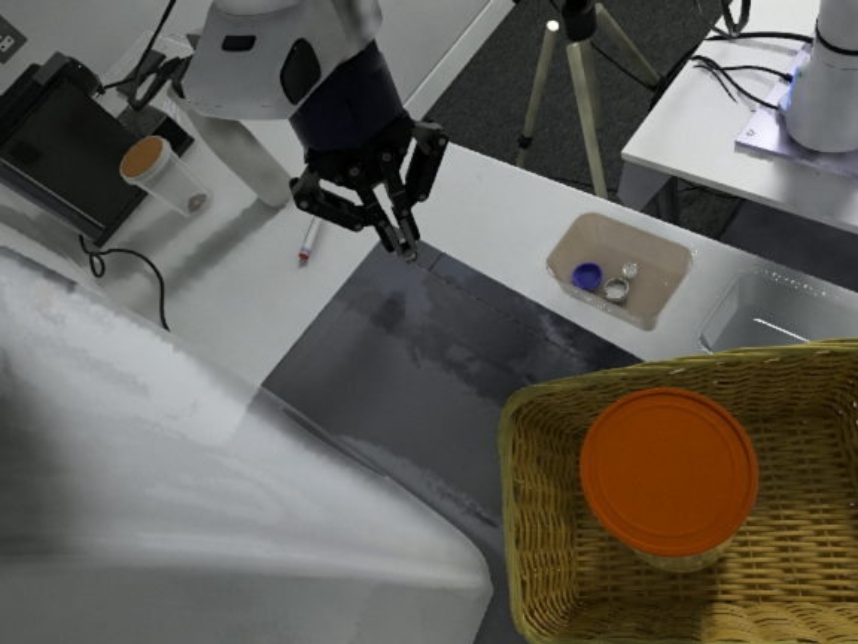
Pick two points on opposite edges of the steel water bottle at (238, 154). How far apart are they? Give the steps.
Physical span ≈ 7.0 cm
Edge pixels: (226, 166), (256, 137)
Span in the image = √((256 - 226)² + (166 - 137)²) = 42 px
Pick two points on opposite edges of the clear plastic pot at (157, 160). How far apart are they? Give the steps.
Physical span ≈ 8.6 cm
Edge pixels: (152, 195), (184, 162)
Span in the image = √((184 - 152)² + (195 - 162)²) = 46 px
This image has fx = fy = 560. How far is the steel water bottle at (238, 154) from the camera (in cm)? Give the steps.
Depth = focal length · physical span / span in the image = 560 · 7.0 / 42 = 93.3 cm
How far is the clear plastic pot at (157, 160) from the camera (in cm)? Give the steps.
Depth = focal length · physical span / span in the image = 560 · 8.6 / 46 = 104.7 cm
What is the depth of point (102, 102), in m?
1.47
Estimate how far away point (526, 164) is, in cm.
207.5
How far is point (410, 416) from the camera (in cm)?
46.6
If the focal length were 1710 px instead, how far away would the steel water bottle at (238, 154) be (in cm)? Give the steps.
Depth = focal length · physical span / span in the image = 1710 · 7.0 / 42 = 285.0 cm
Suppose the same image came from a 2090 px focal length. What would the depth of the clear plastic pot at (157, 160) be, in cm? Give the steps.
Depth = focal length · physical span / span in the image = 2090 · 8.6 / 46 = 390.7 cm
